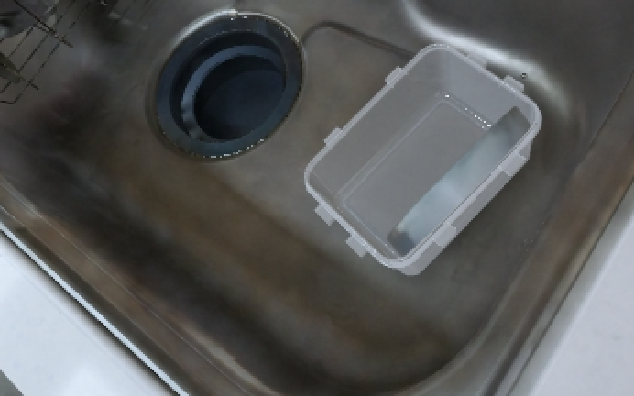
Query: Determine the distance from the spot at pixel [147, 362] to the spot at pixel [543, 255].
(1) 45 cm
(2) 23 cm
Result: 2
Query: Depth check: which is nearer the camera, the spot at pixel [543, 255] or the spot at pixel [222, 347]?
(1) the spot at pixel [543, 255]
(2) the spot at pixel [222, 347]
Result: 1
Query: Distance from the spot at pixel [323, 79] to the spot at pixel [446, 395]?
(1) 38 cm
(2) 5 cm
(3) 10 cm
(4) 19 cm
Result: 1
